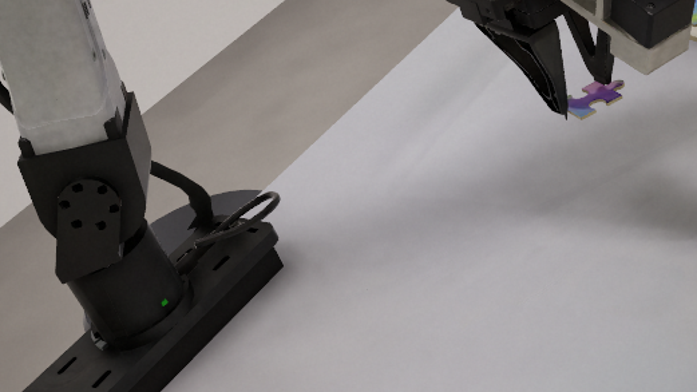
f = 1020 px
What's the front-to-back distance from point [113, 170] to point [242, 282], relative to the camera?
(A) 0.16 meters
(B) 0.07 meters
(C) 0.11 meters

C

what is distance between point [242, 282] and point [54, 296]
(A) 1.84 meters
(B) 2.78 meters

A

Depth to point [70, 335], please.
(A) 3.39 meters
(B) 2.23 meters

B

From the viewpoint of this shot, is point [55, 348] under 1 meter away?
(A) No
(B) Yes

A

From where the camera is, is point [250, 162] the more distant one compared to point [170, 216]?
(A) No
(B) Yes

B

